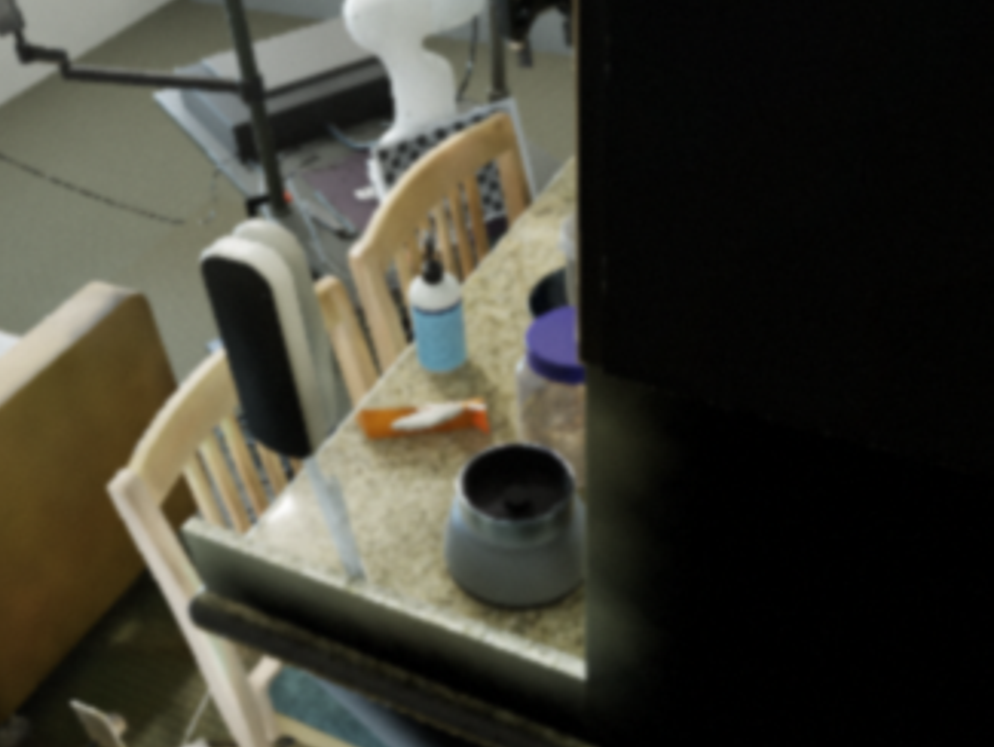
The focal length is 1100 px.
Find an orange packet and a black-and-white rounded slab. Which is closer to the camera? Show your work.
Orange packet: at (380, 427), depth: about 137.9 cm
Black-and-white rounded slab: at (258, 274), depth: about 83.1 cm
Compare the depths: 83.1 < 137.9
Closer to the camera: black-and-white rounded slab
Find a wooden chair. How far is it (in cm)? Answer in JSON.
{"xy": [160, 466], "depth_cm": 132.4}
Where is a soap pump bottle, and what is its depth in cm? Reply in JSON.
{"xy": [448, 350], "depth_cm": 144.7}
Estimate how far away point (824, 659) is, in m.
0.820
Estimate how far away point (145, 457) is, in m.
1.302
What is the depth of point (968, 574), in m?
0.701
